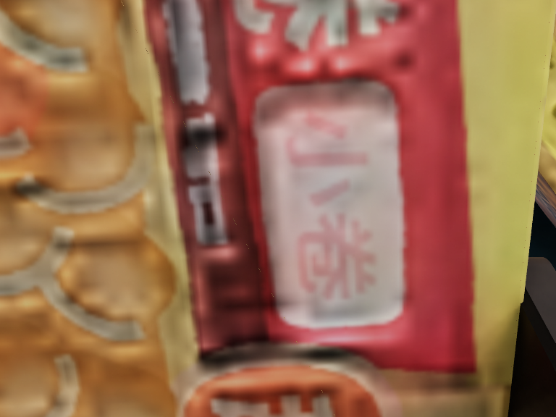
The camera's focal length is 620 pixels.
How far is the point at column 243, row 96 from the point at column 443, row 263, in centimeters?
Approx. 3.0cm
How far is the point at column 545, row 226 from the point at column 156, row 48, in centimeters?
Approx. 15.2cm
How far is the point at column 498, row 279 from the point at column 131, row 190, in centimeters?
Approx. 4.3cm
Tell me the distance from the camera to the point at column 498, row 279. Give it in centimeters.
Approx. 7.3cm
